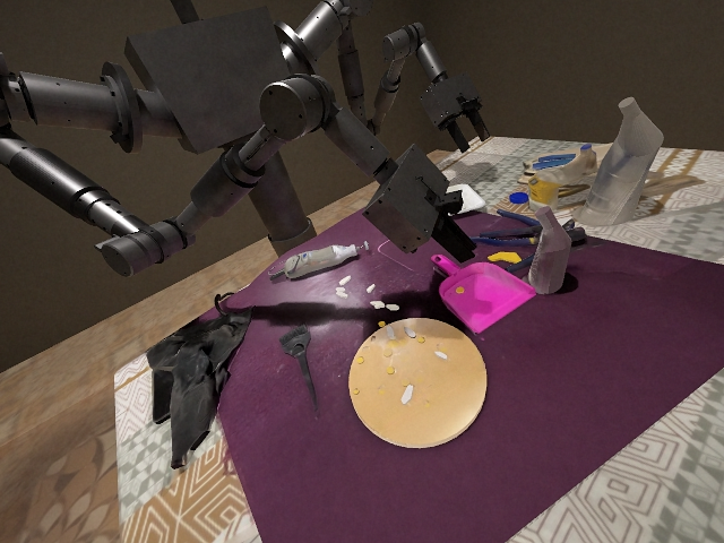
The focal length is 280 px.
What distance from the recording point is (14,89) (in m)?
0.456

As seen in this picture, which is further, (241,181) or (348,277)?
(348,277)

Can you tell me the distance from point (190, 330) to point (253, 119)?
1.740 feet

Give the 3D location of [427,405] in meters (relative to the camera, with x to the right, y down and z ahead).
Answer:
(0.091, 0.188, 0.390)

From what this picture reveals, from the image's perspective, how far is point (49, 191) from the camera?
449 mm

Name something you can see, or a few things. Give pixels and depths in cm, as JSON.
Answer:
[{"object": "tall translucent bottle", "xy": [619, 175], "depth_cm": 55.2}, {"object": "crumpled black cloth", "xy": [190, 413], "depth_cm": 47.1}, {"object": "yellow label plastic bottle", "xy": [546, 191], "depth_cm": 63.3}, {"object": "pink dustpan", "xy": [471, 306], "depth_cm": 51.0}, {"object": "round yellow-orange disc", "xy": [454, 408], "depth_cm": 37.8}]

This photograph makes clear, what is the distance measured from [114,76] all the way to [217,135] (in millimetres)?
190

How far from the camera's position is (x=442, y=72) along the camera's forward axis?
0.705 metres

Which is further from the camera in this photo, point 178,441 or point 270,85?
point 178,441

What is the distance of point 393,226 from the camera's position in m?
0.356

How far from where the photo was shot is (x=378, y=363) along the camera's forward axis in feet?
1.506

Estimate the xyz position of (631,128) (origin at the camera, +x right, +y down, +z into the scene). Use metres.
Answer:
(0.478, -0.254, 0.494)

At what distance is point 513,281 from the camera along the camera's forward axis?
1.696 feet

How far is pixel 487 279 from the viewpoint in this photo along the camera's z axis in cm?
54.8

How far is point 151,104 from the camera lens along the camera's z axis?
589 millimetres

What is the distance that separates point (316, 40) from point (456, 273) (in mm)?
699

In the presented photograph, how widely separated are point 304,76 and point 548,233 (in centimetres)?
40.7

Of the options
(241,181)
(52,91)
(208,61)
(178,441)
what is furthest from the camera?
(208,61)
